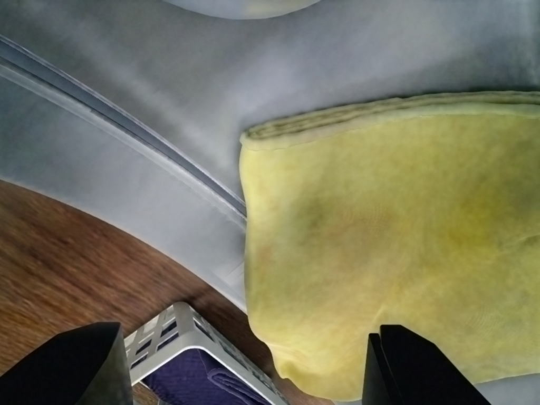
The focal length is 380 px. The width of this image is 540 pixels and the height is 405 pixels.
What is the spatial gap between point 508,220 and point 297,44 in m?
0.079

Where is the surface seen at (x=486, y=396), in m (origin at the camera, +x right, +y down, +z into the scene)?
(0.076, 0.068, 0.134)

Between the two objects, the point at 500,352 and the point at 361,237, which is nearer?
the point at 361,237

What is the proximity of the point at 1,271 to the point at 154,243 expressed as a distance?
135 millimetres

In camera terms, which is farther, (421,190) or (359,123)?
(421,190)

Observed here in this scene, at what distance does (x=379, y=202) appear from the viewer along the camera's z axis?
10.3 cm

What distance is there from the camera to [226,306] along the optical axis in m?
0.245

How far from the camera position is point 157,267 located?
0.728 ft

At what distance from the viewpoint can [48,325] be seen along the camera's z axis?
21.9 cm

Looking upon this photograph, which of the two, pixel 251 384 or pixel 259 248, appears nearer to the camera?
pixel 259 248

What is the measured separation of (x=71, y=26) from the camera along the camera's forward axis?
0.143 ft

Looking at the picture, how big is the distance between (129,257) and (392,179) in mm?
163

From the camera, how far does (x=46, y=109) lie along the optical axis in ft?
0.234

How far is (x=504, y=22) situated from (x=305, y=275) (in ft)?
0.266

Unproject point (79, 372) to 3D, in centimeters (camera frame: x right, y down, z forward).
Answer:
(-3.1, 2.8, 6.2)

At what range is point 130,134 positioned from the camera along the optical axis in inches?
2.62

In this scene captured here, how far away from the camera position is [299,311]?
0.334 ft
